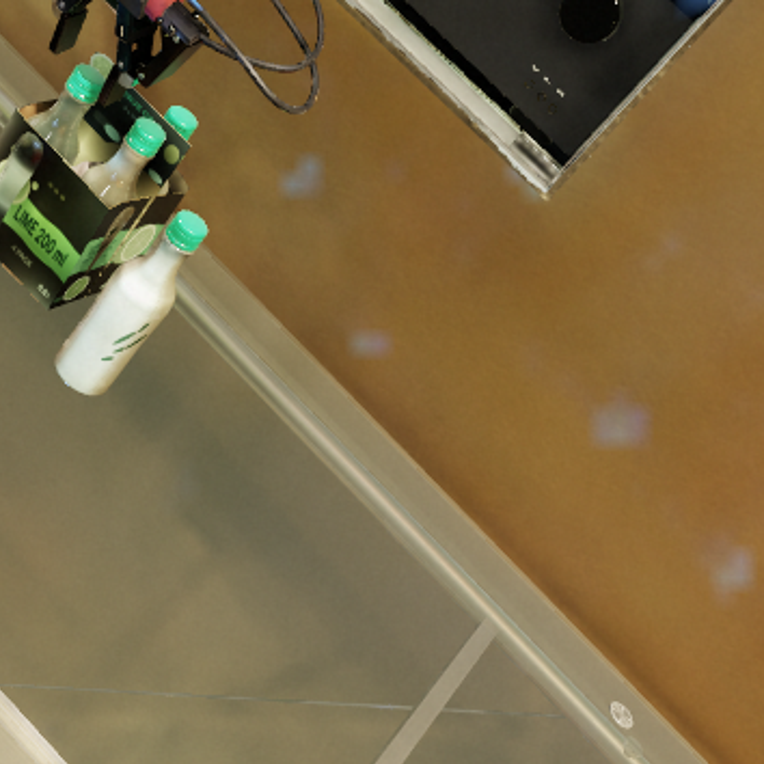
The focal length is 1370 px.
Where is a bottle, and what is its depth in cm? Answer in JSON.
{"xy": [121, 173], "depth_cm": 101.8}
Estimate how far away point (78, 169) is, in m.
1.045
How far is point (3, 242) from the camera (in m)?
1.071
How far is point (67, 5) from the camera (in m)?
0.968
